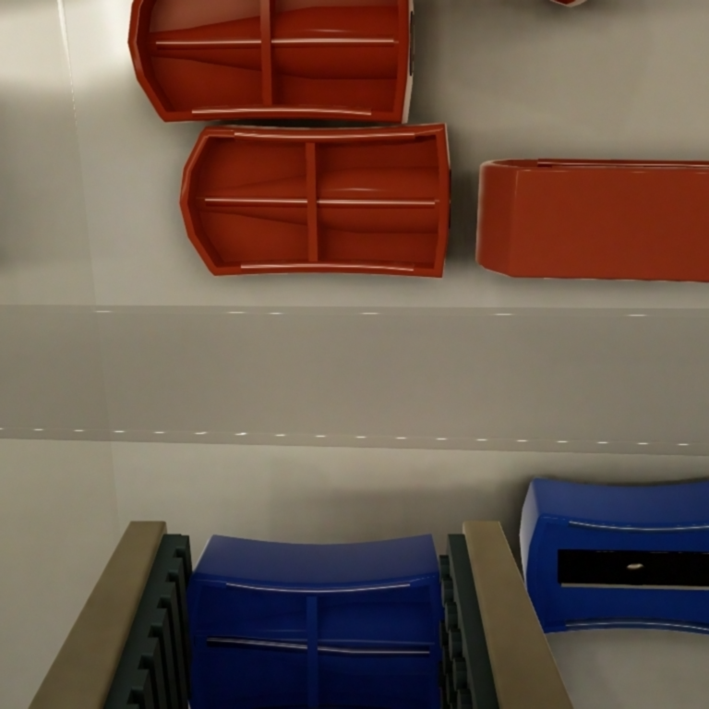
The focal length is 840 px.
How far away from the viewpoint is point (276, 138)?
0.11 metres

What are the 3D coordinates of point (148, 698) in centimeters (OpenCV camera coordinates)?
(-1.9, 3.2, 7.9)

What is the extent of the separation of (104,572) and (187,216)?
0.05m

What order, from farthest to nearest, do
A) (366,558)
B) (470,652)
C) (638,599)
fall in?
(638,599) → (366,558) → (470,652)

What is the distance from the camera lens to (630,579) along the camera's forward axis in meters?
0.12

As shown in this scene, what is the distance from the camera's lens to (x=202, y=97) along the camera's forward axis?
0.370 ft

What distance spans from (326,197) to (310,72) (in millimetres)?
16

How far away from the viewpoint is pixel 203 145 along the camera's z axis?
111 millimetres

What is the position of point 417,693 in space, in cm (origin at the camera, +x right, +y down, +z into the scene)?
(0.8, 4.2, 10.4)

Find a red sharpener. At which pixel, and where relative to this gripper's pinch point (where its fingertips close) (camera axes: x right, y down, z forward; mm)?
(528, 215), offset (26, -47, 1)

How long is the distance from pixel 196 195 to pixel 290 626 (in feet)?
0.19

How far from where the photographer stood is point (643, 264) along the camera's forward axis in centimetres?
10.3

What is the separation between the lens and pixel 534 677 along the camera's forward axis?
0.252ft

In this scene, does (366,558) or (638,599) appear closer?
(366,558)

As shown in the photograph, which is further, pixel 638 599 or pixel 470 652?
pixel 638 599

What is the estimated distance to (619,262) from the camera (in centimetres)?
10.3

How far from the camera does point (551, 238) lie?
0.10 m

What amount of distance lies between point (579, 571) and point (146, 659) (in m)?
0.07
